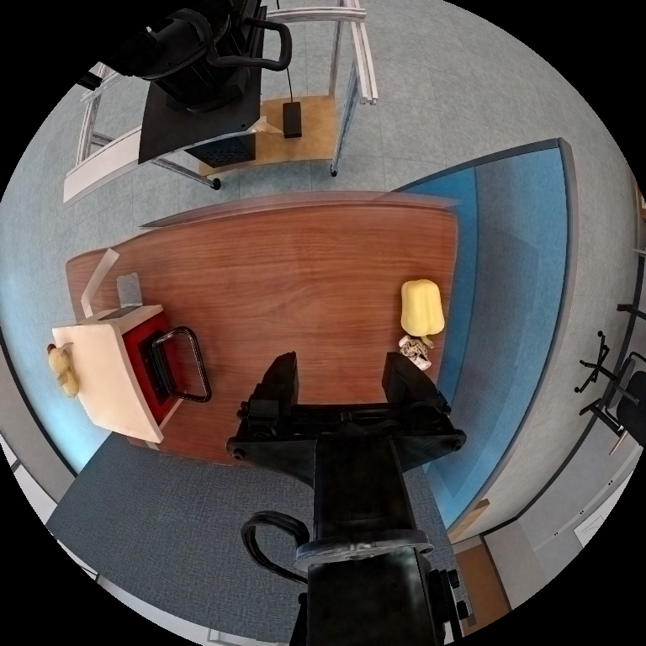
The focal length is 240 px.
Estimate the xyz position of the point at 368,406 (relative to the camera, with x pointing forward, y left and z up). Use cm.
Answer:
(10.2, -2.1, -3.8)

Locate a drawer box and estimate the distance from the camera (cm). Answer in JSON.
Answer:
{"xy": [102, 374], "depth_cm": 17.7}

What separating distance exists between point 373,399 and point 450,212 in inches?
10.21

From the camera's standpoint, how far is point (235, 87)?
14.3 centimetres

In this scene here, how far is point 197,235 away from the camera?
9.12 inches

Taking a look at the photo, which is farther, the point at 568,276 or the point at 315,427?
the point at 568,276

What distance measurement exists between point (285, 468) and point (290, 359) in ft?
0.191

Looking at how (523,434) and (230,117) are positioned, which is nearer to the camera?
(230,117)

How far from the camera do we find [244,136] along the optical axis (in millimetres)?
509

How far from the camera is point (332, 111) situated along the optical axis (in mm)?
591

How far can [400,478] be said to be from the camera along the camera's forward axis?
6.1cm

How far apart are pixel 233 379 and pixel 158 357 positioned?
10.4 centimetres

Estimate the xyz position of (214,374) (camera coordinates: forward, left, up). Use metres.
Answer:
(0.292, 0.145, -0.070)

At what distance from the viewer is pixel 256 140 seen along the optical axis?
625 millimetres

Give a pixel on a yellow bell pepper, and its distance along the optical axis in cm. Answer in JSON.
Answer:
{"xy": [426, 309], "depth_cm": 22.5}

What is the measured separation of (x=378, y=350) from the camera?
0.927 ft

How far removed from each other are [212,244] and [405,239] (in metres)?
0.215

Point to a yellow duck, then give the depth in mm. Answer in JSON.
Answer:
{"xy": [66, 379], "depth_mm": 157}

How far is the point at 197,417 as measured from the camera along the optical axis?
32.0 cm

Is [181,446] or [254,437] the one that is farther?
[181,446]
